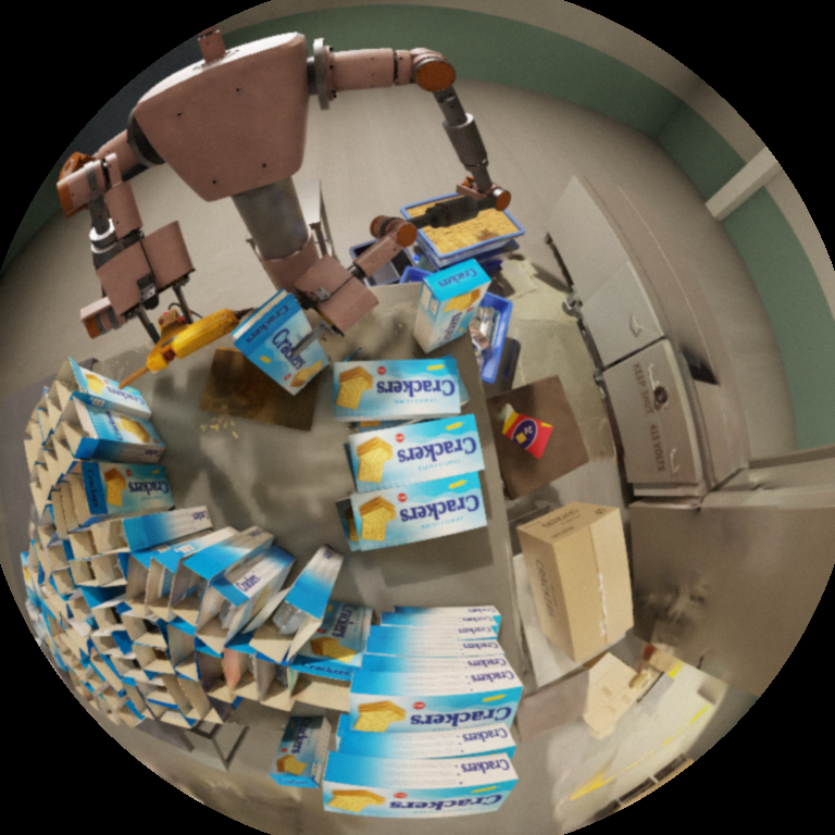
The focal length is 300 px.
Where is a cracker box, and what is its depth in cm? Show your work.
Pixel: (383, 462)
Edge pixels: (353, 464), (479, 442)
Span in pixels = √((479 − 353)² + (464 − 442)²) = 128 px
Physical span ≈ 24.4 cm
Distance = focal length × physical span ÷ span in pixels = 300 × 24.4 ÷ 128 = 57.2 cm
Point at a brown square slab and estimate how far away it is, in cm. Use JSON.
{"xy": [557, 459], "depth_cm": 92.8}
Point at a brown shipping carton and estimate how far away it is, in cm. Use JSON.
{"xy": [581, 544], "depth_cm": 65.0}
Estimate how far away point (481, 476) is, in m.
0.69
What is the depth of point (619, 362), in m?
1.36
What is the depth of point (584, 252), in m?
1.39
